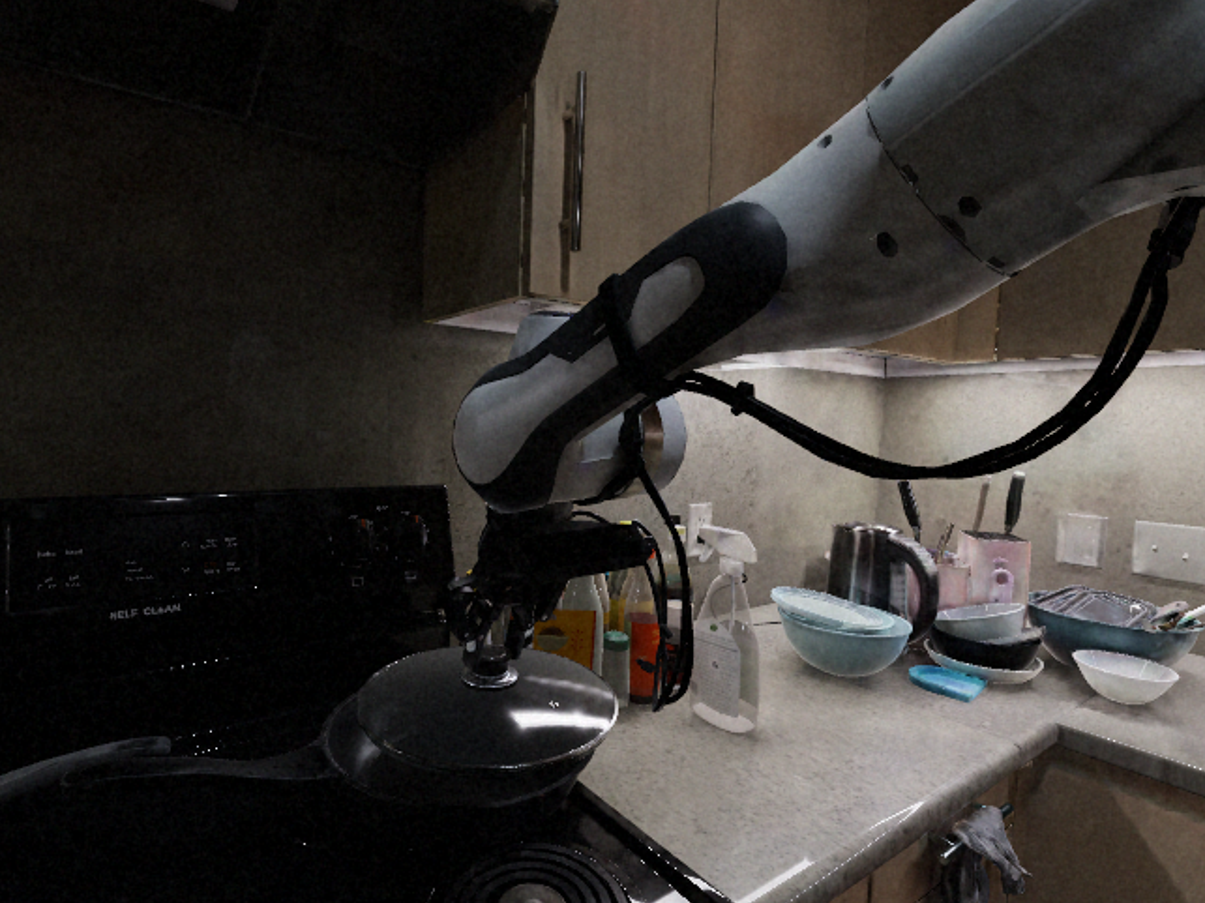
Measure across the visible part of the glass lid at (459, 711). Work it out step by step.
True size ≈ 25.4 cm
Edge pixels: (356, 711), (618, 711)
Size in pixels = 618 - 356 = 262 px
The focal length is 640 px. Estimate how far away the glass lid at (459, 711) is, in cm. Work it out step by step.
Distance = focal length * true size / size in pixels = 640 * 25.4 / 262 = 62.0 cm
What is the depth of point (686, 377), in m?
0.340
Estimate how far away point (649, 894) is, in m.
0.522
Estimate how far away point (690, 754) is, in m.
0.840
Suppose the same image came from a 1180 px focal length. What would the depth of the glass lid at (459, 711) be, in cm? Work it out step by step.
Distance = focal length * true size / size in pixels = 1180 * 25.4 / 262 = 114.4 cm
